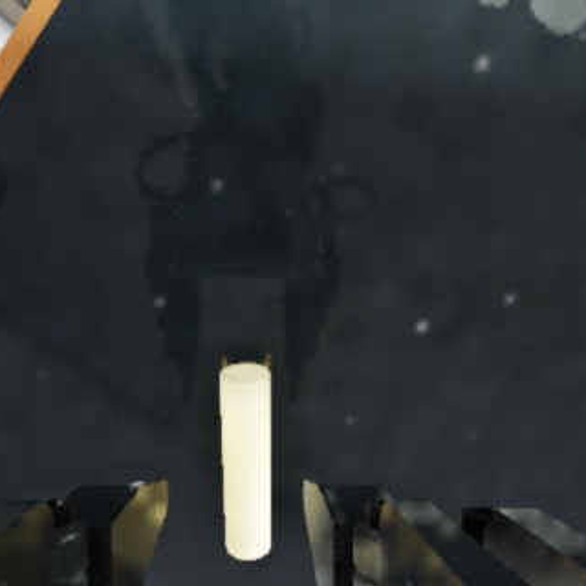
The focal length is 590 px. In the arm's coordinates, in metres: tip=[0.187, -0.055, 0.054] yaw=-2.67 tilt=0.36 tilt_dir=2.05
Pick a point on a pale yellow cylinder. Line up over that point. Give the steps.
Pale yellow cylinder: at (246, 412)
Where the gripper would land: (237, 462)
Offset right in the image ~ 0.002 m
Offset up in the image ~ 0.016 m
Image right, in the arm's axes = (cos(yaw), sin(yaw)) = (cos(-2.67), sin(-2.67)) = (-0.891, -0.454)
Image up, in the arm's axes = (-sin(yaw), cos(yaw)) = (0.454, -0.891)
Move = offset right * image right + offset up * image up = 0.002 * (-0.891, -0.454) + 0.016 * (0.454, -0.891) = (0.005, -0.015) m
New position = tip + move = (0.187, -0.055) + (0.005, -0.015) = (0.192, -0.070) m
Length of the move = sqrt(0.005**2 + (-0.015)**2) = 0.016 m
Already lined up (within 0.02 m)? 0.016 < 0.02, so yes
